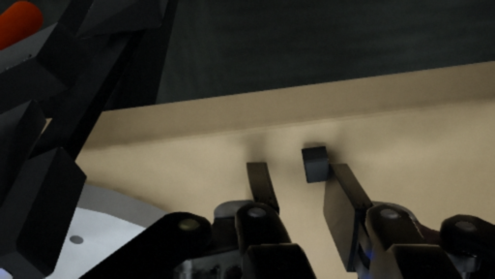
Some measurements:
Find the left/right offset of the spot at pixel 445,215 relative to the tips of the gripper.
Right 66 mm

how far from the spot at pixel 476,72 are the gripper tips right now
79 mm

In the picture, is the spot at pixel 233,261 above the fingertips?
No

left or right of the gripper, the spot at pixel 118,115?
Left

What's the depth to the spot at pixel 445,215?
195 mm

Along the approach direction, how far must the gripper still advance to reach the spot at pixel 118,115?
23 mm

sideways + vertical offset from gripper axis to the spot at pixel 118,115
Left 67 mm and up 23 mm

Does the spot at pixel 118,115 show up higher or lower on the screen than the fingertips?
Higher

